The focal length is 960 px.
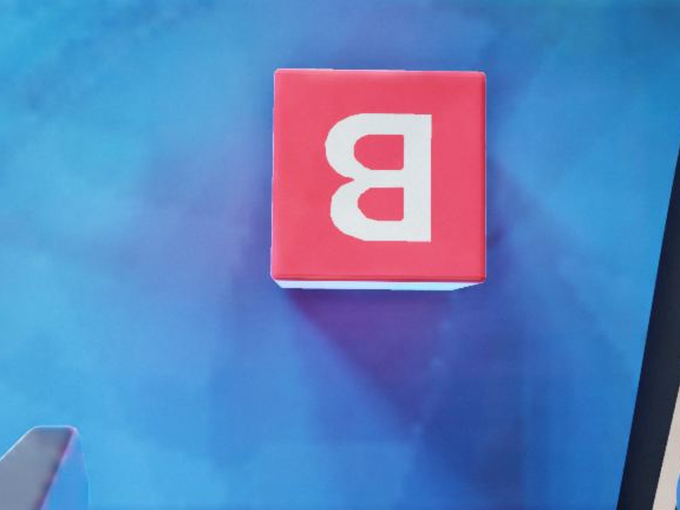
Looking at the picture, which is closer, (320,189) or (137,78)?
(320,189)

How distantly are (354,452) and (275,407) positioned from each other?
15mm

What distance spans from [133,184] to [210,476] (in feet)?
0.167

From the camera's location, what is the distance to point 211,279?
162mm

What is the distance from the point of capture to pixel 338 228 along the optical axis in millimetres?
133

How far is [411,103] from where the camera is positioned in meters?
0.134

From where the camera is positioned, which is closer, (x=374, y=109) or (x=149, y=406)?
(x=374, y=109)

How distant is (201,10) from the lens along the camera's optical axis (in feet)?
0.543

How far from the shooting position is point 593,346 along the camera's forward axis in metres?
0.163

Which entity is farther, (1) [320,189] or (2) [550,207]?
(2) [550,207]

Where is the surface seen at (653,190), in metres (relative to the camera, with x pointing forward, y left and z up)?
(0.165, -0.054, 0.011)

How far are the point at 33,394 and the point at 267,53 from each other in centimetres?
7.0

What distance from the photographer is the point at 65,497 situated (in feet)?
0.291

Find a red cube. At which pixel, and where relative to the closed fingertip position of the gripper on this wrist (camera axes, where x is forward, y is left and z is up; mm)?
(412, 136), offset (37, -6, 37)

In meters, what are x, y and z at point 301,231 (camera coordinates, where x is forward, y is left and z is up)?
(0.133, 0.005, 0.003)

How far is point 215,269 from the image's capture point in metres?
0.163

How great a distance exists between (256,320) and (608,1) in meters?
0.082

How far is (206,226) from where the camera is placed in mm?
163
